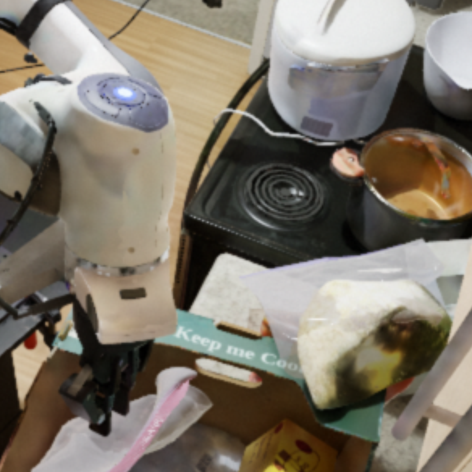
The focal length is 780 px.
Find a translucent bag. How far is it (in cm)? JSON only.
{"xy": [346, 353], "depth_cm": 89.6}
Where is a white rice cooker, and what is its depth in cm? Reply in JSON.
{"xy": [325, 31], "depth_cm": 138.5}
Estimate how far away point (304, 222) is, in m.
1.48
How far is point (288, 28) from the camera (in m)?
1.40
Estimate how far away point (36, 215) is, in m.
1.43
